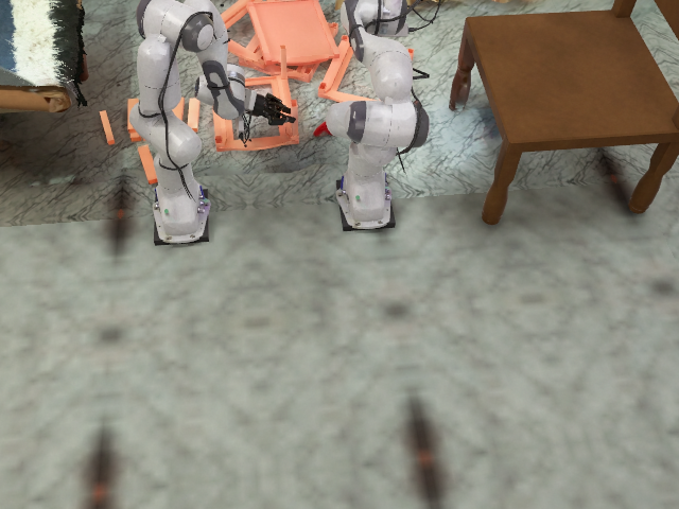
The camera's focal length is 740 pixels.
1. What depth would a depth sensor at the camera report for the wooden chair near (x=547, y=54)?
Options: 2.35m | 1.59m | 3.48m
2.35m
2. Could you estimate how much farther point (x=221, y=86) is from the camera than point (x=402, y=126)?
Options: 0.18m | 0.67m | 0.35m | 1.30m
0.35m
3. Give the 3D distance separating the wooden chair near (x=547, y=54) and point (x=186, y=186).
Options: 1.21m | 0.68m
1.21m
4. Determine whether point (x=142, y=118) or point (x=255, y=15) is closer to the camera.
Options: point (x=255, y=15) | point (x=142, y=118)
point (x=142, y=118)
